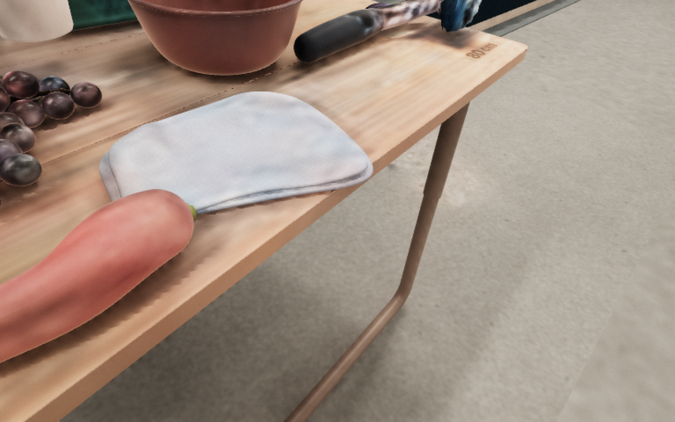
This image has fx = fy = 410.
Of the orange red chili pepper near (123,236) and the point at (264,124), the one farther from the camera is the point at (264,124).
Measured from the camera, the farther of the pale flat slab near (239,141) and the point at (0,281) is the pale flat slab near (239,141).
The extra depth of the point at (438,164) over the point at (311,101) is 7.8 inches.
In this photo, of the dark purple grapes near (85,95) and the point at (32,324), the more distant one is the dark purple grapes near (85,95).
